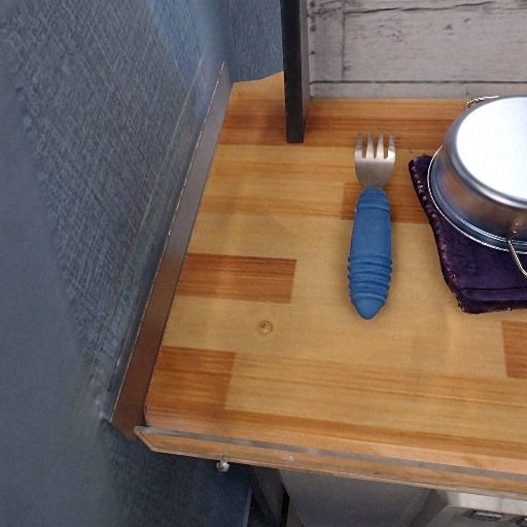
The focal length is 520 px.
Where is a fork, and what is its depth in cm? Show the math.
Location: (367, 249)
Opposite edges: (353, 225), (391, 226)
Size in pixels = √((391 − 353)² + (226 − 225)²) = 38 px
Real size ≈ 2.0 cm
Depth = focal length × real size ÷ size in pixels = 520 × 2.0 ÷ 38 = 27.4 cm
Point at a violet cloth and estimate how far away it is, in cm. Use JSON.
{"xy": [495, 276], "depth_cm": 26.3}
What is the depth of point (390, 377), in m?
0.252
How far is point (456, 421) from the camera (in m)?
0.237
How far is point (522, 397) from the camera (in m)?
0.239
